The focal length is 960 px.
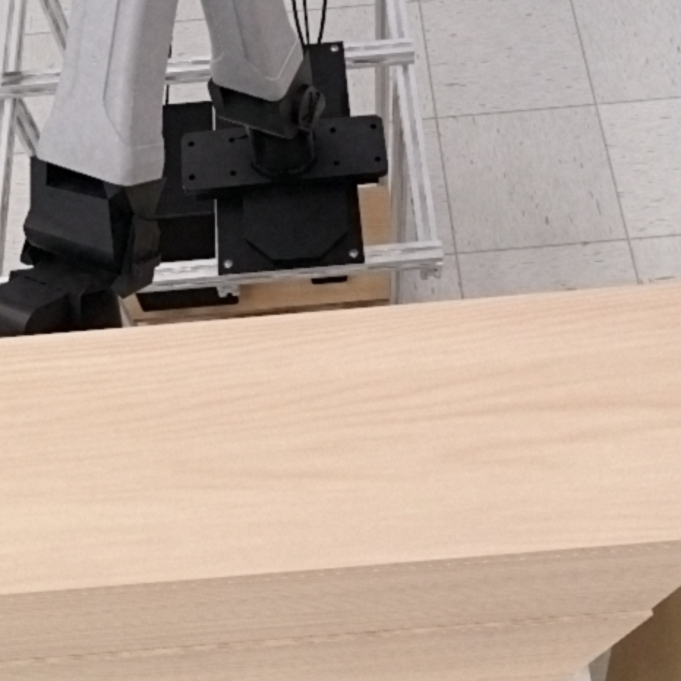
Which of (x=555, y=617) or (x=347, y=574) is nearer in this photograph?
(x=347, y=574)

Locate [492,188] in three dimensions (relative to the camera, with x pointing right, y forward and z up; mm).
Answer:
(279, 1760, 279)

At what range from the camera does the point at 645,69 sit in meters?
1.872

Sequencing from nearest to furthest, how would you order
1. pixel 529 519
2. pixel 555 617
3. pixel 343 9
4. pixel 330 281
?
pixel 529 519
pixel 555 617
pixel 330 281
pixel 343 9

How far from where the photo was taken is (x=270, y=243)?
908 millimetres

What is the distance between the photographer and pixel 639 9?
1942mm

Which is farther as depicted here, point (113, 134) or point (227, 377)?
point (113, 134)

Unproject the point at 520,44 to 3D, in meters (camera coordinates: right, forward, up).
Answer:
(0.357, 1.913, 0.586)

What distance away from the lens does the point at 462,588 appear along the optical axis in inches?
15.17

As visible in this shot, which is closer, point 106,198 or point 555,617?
point 555,617

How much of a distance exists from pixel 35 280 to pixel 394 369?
1.003 feet

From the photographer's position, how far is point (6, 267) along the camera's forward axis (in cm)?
172.3

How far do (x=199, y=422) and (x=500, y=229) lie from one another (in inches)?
55.61

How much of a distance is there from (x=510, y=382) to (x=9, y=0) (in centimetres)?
96.0

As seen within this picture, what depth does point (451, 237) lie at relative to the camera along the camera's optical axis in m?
1.715

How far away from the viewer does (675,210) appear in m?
1.723

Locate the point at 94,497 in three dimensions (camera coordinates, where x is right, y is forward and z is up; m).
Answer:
(-0.092, 0.355, -0.059)

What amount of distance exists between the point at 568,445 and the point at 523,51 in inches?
66.31

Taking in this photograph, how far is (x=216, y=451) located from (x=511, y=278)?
1363mm

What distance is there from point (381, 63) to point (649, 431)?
0.762 m

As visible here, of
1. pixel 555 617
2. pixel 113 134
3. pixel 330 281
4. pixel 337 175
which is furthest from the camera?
pixel 330 281

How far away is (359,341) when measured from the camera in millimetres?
381

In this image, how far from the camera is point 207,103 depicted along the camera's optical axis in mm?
1424
